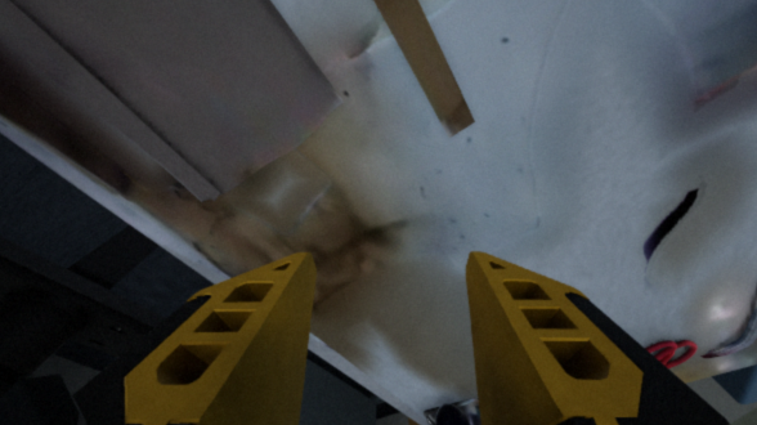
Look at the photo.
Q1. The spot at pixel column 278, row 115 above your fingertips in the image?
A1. Yes

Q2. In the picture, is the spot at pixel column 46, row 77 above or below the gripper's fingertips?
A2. Above

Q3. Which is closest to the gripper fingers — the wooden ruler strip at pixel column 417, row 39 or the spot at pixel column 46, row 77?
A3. The wooden ruler strip

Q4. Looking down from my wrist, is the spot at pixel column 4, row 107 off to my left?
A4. Yes

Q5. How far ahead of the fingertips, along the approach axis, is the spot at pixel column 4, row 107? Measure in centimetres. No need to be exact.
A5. 12 cm

